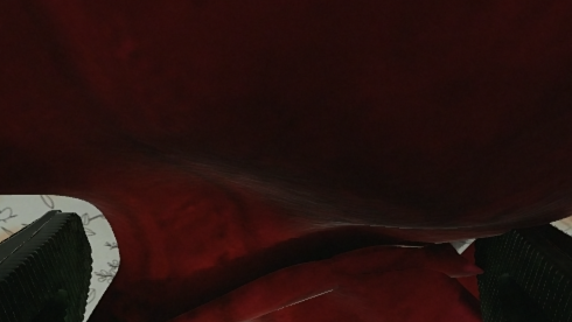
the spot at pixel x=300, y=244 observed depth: 4 inches
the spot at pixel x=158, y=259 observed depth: 4 inches
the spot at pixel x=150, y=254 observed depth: 4 inches
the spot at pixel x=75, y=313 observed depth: 4 inches
